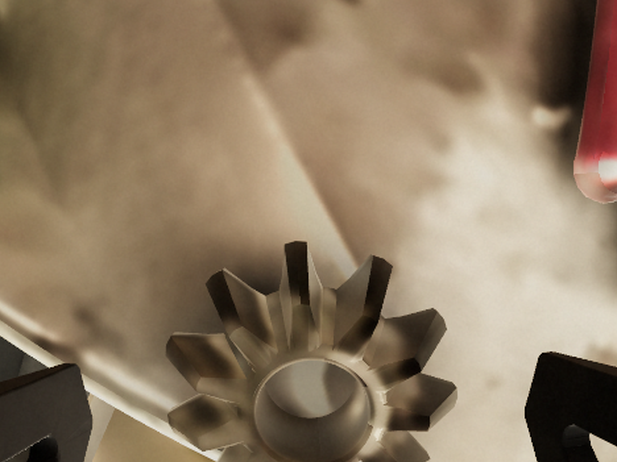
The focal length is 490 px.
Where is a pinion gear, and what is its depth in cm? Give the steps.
Pixel: (293, 457)
Edge pixels: (213, 334), (428, 431)
Apparent size = sqrt((428 - 213)^2 + (431 - 334)^2) = 236 px
True size ≈ 4.6 cm
Distance = focal length * true size / apparent size = 490 * 4.6 / 236 = 9.6 cm
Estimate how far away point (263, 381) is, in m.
0.085
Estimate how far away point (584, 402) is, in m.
0.064
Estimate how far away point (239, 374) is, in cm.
8.6
